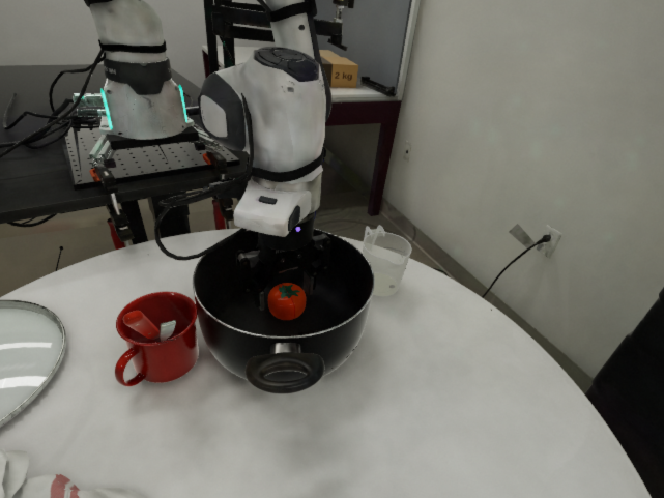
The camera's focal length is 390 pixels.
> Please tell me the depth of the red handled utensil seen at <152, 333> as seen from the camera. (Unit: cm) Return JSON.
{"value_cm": 43.6}
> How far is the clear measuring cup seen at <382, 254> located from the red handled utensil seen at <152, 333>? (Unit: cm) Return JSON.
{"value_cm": 40.2}
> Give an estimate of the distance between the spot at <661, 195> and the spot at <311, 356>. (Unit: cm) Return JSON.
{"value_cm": 118.6}
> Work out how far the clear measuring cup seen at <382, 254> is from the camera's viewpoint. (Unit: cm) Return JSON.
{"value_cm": 69.9}
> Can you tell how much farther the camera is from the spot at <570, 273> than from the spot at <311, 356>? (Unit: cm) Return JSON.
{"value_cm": 94.8}
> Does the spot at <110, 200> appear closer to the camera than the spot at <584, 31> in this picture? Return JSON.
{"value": true}
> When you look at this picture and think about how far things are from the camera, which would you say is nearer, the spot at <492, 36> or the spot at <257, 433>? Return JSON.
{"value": "spot at <257, 433>"}
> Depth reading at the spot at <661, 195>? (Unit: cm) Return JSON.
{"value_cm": 107.0}
